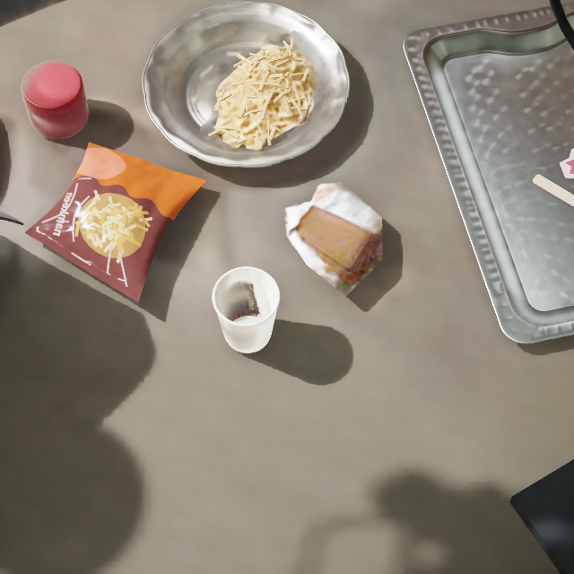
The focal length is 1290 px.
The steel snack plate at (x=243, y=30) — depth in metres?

1.182 meters.

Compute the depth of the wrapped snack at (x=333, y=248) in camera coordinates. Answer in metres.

1.049 meters.

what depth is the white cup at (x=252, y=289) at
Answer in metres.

1.021 meters.

